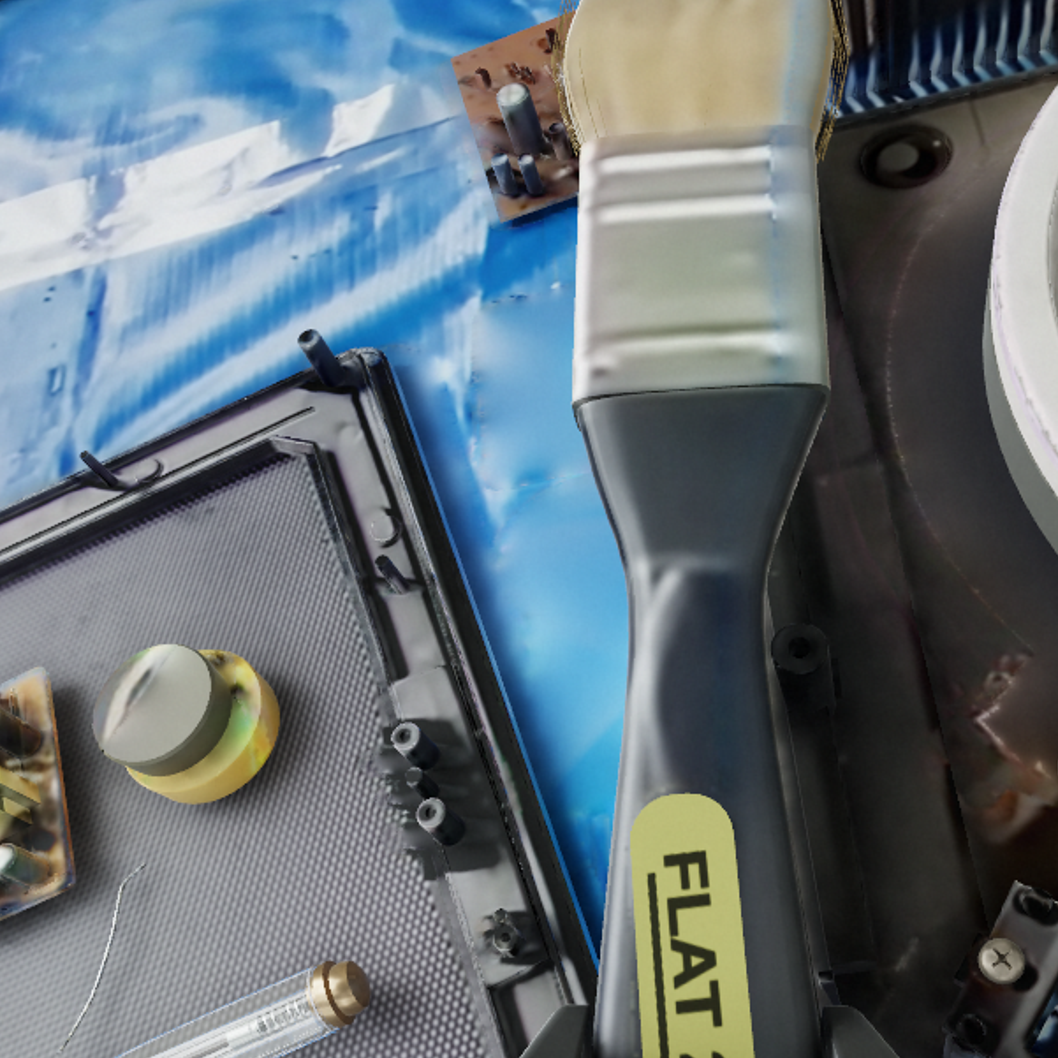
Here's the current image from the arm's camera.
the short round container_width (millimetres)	31
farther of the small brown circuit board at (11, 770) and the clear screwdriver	small brown circuit board
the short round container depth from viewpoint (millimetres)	275
